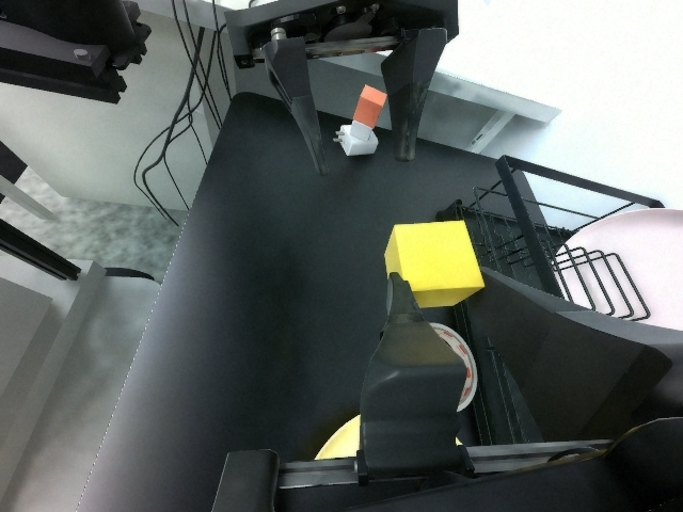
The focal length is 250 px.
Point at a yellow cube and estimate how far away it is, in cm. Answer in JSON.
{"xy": [450, 267], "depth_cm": 10.9}
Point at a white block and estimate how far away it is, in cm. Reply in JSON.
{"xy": [347, 144], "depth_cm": 40.2}
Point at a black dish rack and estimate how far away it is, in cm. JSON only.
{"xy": [544, 276], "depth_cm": 22.6}
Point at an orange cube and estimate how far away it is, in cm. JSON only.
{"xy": [370, 115], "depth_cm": 35.8}
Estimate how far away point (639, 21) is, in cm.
41.3
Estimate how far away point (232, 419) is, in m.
0.22
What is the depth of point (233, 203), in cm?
31.4
